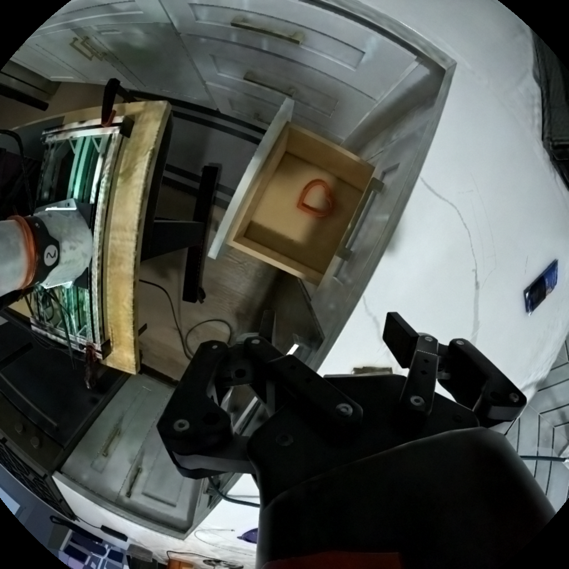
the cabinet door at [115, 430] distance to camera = 29.3 in
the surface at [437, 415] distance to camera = 2.6 in
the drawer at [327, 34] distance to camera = 10.3 in
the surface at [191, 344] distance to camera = 49.0 in
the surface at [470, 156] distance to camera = 8.5 in
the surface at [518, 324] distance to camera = 11.1 in
